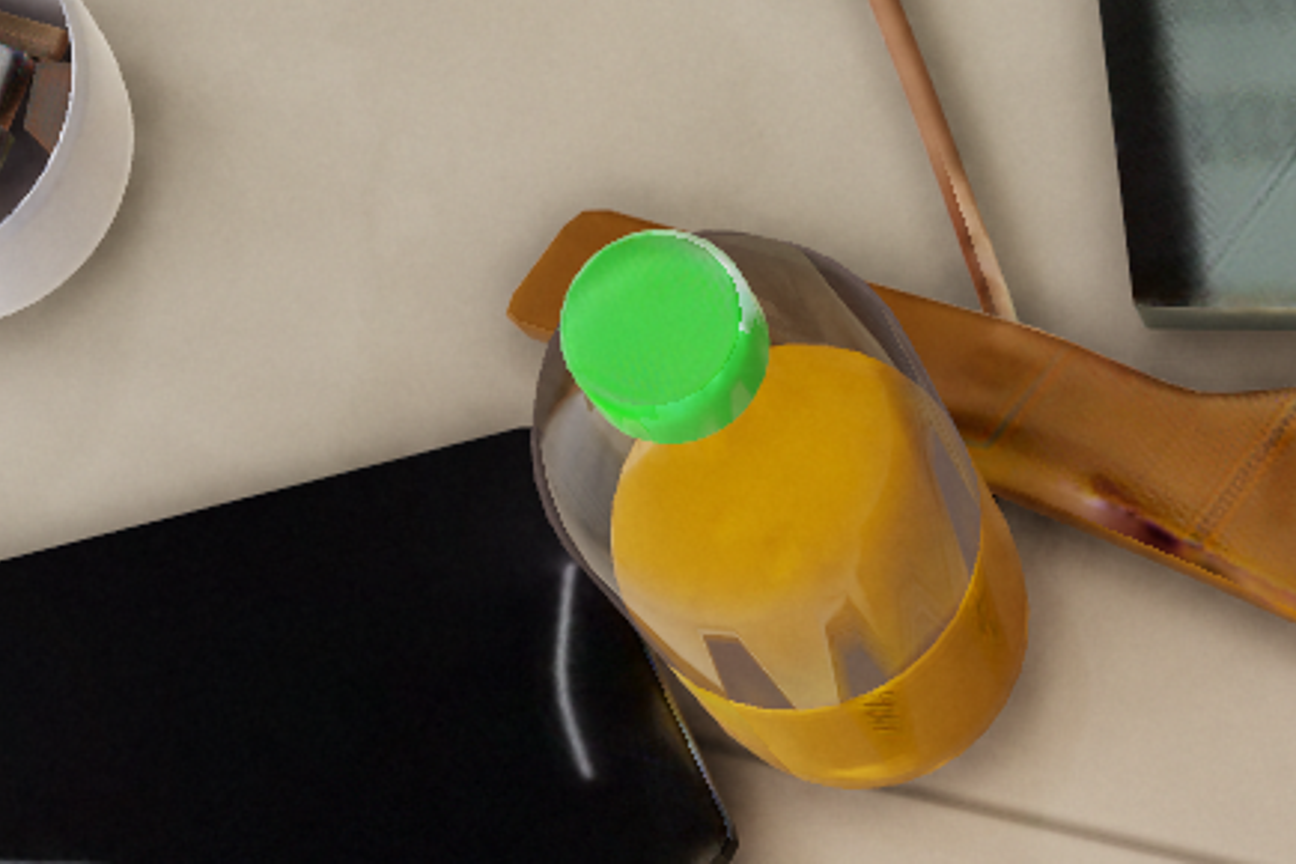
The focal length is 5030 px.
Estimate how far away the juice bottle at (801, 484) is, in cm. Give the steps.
Actual size: about 6.4 cm
Endpoints: (637, 628), (926, 375)
Apparent size = sqrt((926 - 637)^2 + (628 - 375)^2) = 384 px
Distance from the camera = focal length * actual size / apparent size = 5030 * 6.4 / 384 = 83.8 cm
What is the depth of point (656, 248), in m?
0.768
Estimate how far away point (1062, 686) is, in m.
0.944
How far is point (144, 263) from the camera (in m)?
1.009
